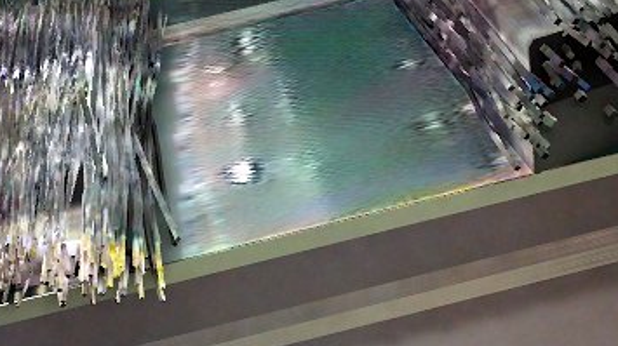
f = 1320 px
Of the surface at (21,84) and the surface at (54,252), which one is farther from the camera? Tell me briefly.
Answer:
The surface at (21,84), I'd say.
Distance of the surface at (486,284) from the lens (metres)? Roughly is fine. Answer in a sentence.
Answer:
I'd estimate 2.1 m.
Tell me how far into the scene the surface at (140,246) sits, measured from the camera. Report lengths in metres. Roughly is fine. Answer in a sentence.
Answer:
It's roughly 1.4 m from the lens.
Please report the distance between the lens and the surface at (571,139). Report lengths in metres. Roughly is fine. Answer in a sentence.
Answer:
I'd estimate 1.4 m.
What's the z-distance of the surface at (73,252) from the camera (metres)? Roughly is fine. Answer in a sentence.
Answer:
The camera is 1.4 m from the surface at (73,252).
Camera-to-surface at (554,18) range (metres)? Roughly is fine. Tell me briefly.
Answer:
About 1.3 m from the camera.
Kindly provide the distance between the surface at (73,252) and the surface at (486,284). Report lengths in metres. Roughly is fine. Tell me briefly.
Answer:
Just about 0.9 m.
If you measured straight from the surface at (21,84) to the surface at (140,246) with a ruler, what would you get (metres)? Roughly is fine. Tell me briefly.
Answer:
~0.3 m
